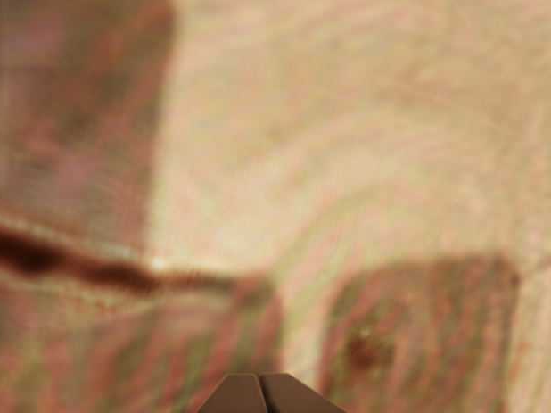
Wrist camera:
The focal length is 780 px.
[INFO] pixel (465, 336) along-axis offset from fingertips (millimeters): 39
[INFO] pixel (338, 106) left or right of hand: right
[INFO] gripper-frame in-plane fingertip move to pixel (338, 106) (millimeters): 14 to the right, then 38 up
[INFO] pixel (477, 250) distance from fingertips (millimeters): 60
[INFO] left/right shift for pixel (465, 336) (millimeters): 44 to the right
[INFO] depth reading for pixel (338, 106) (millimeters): 119
